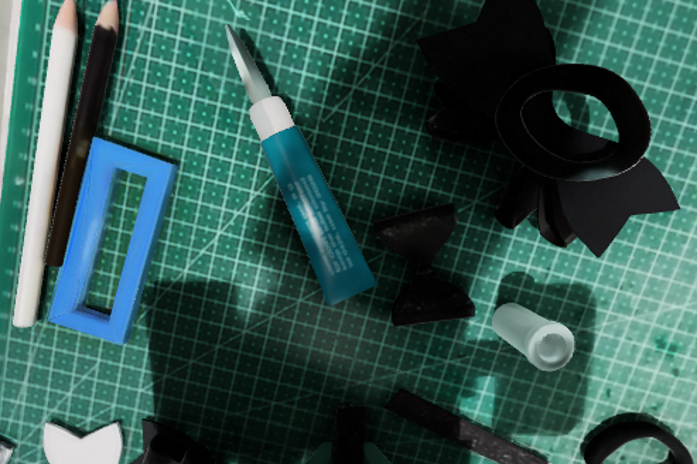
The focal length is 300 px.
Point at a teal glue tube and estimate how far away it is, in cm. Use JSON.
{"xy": [337, 244], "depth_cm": 12.4}
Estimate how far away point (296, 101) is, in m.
0.122
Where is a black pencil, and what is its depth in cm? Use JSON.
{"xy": [94, 99], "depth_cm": 11.7}
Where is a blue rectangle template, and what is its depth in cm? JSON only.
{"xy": [69, 293], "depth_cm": 12.9}
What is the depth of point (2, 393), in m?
0.142
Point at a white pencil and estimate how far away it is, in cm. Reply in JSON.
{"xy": [57, 77], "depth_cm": 11.5}
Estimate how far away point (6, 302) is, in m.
0.136
